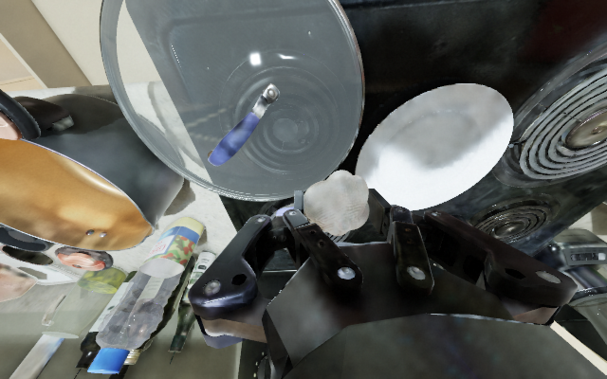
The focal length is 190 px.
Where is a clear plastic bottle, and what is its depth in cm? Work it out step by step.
Location: (157, 274)
Edges: (135, 274), (168, 297)
Size in pixels = sqrt((168 - 135)^2 + (297 - 274)^2) = 40 px
Physical size ≈ 8.1 cm
Distance from the camera = focal length * physical size / size in pixels = 190 * 8.1 / 40 = 38.5 cm
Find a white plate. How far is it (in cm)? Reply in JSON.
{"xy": [411, 162], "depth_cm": 31.3}
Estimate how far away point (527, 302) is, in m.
0.070
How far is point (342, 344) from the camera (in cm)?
3.7
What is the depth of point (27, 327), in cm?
59.0
